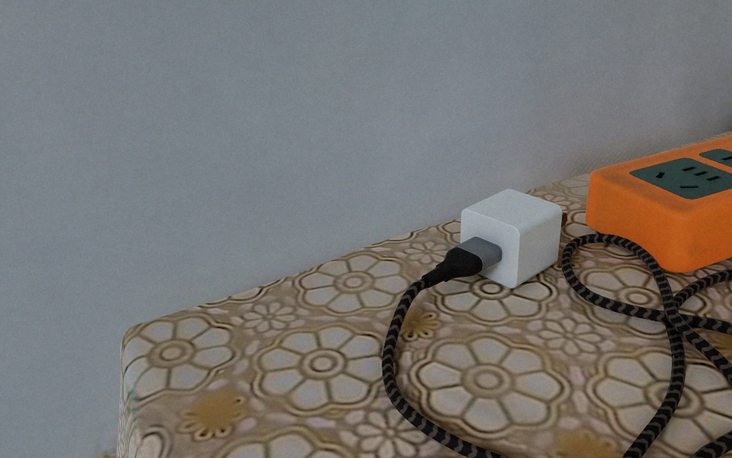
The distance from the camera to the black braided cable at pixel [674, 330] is 21.9cm.
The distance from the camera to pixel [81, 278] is 25.8cm.
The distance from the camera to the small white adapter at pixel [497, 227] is 24.9cm.
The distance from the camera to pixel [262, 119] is 27.3cm.
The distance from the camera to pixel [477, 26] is 31.1cm.
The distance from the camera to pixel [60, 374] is 26.9cm.
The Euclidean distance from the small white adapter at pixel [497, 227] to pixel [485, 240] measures 0.8cm.
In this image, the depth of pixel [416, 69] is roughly 30.2cm.
